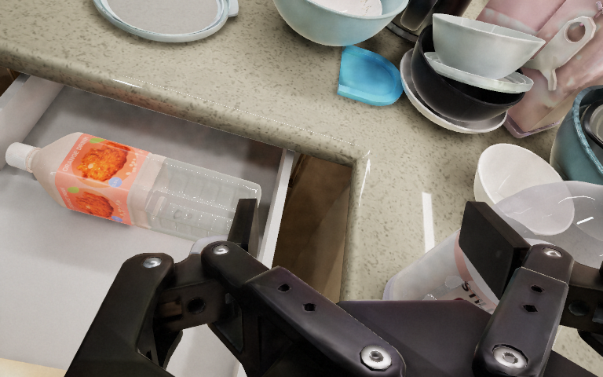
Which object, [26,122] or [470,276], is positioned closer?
[470,276]

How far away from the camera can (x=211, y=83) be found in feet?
1.62

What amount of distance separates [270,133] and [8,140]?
0.34m

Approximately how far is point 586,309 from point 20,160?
0.55 meters

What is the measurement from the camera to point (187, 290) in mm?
106

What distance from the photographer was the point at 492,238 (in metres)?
0.14

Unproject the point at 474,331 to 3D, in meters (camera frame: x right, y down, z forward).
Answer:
(0.040, 0.033, 0.087)

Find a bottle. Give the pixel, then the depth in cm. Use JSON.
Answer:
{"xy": [141, 197], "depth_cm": 43.8}

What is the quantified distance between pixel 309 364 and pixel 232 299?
4.3cm

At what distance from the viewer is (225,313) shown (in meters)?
0.11

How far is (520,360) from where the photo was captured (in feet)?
0.23

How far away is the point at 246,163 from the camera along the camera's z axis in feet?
1.96

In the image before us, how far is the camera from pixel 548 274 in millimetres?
103

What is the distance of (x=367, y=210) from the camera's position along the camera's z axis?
1.494 ft

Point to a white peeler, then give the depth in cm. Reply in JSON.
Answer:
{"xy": [546, 62], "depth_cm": 53.7}

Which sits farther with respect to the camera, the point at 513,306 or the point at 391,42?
the point at 391,42

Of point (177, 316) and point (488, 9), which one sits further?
point (488, 9)

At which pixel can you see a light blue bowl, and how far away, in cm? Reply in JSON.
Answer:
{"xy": [309, 23], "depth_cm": 51.3}

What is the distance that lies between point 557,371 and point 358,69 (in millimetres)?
554

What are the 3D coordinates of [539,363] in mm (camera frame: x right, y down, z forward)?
(44, 33, 71)
